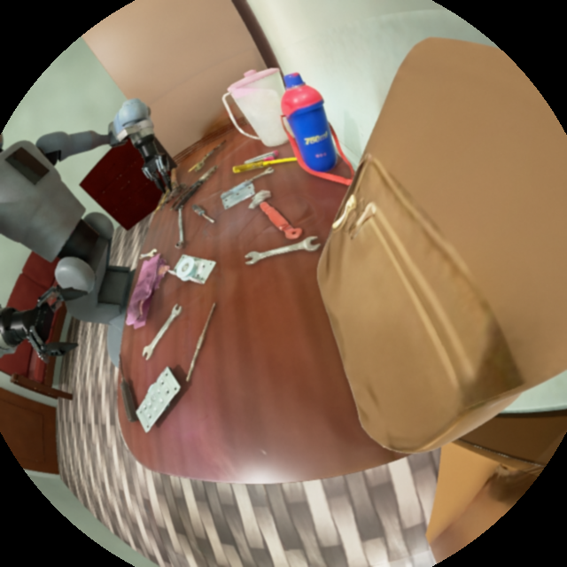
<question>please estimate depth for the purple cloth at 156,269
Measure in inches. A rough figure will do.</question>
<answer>19 inches</answer>
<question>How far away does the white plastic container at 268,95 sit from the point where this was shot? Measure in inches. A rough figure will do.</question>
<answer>17 inches</answer>
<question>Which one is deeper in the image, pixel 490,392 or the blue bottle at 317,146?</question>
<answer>The blue bottle at 317,146</answer>
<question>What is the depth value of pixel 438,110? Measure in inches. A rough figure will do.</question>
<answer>3 inches</answer>
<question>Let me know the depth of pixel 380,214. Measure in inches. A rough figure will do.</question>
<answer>6 inches</answer>
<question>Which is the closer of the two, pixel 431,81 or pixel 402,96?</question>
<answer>Pixel 431,81</answer>
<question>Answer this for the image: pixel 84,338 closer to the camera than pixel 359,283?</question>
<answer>No</answer>
